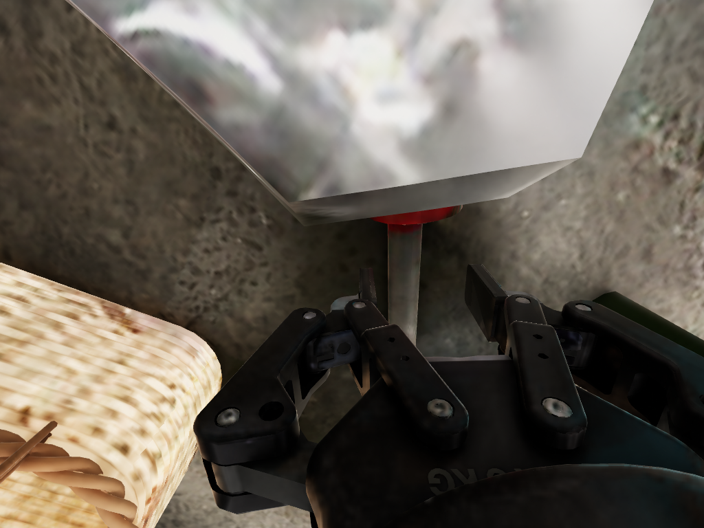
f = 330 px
5.6 cm — is pixel <3, 458> closer than that to the camera? Answer yes or no. Answer: No
Please tell me the depth of pixel <47, 295> as seen from the camera. [cm] Use a full sentence. Answer: From the lens, pixel <47, 295> is about 22.0 cm away.
depth of pixel <359, 407>
[cm] Use a full sentence. Answer: Judging by eye, pixel <359, 407> is 8.3 cm from the camera.
does the camera sit more than 40 cm from pixel <71, 405>
Answer yes or no. Answer: No
Are the camera and pixel <566, 372> separated by more than 3 cm? Answer yes or no. Answer: Yes
Next, the distance between pixel <47, 295> and pixel <71, 405>. [cm] Use a full sentence. Answer: The distance of pixel <47, 295> from pixel <71, 405> is about 9.5 cm.
Say the depth of pixel <426, 363>. [cm] Use a full sentence. Answer: Along the camera's viewing axis, pixel <426, 363> is 8.7 cm out.
